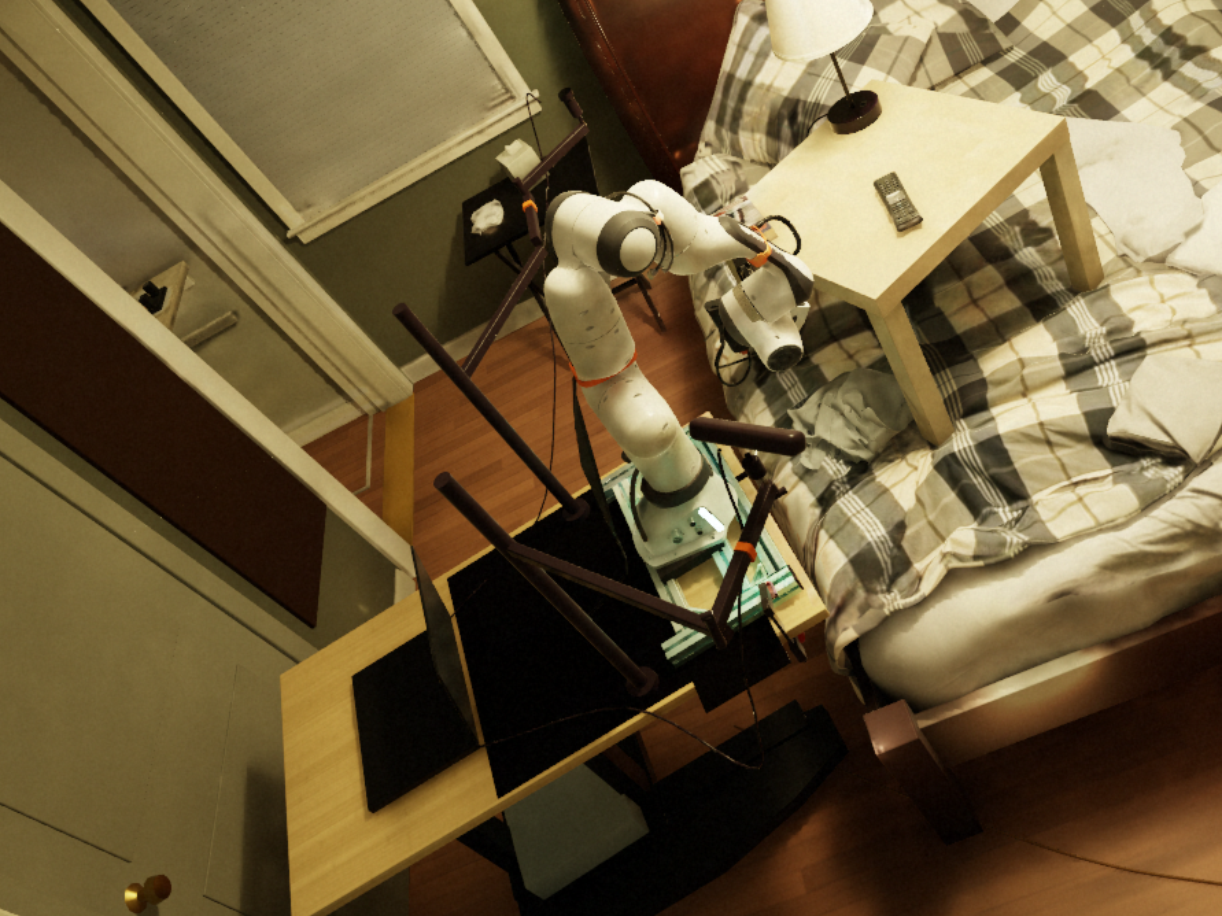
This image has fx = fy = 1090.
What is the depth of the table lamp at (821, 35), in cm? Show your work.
Physical size ≈ 19.5 cm
Endpoints: (772, 43), (865, 28)
Size in the image = √((865 - 772)² + (43 - 28)²) = 94 px
Depth = focal length × physical size / size in the image = 1090 × 19.5 / 94 = 226.1 cm
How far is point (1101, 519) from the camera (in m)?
2.008
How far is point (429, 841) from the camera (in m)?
1.999
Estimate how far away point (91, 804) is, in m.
2.159
